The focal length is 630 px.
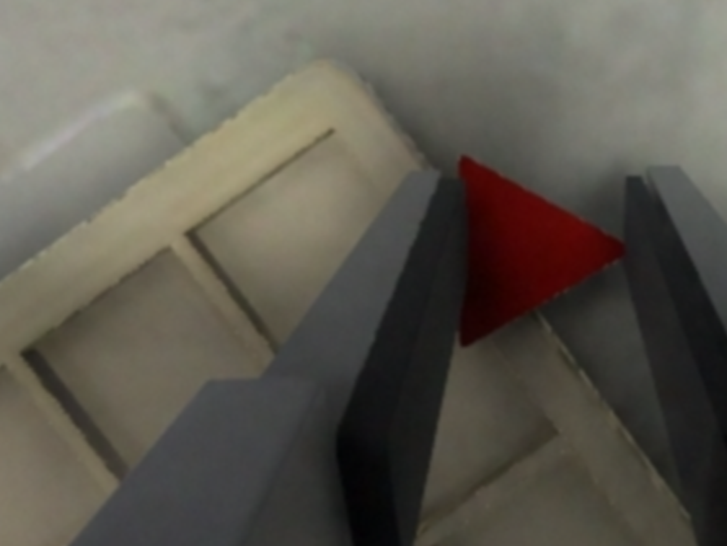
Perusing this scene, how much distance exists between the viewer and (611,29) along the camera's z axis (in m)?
0.088

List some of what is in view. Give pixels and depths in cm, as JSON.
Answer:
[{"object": "red triangle", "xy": [523, 254], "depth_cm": 7.7}]

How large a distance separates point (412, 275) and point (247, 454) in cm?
2.6

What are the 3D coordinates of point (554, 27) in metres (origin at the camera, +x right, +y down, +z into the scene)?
(0.030, -0.038, 0.090)

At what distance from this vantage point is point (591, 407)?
0.090 metres

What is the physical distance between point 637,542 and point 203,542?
0.086 metres

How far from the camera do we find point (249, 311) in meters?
0.102

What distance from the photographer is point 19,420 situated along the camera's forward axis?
4.48 inches

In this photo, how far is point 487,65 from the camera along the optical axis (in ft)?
0.307

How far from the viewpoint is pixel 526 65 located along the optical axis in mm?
92

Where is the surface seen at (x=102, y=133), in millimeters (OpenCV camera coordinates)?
(-37, -22, 109)

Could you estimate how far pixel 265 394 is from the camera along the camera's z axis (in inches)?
1.47

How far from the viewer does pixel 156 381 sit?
10.8cm
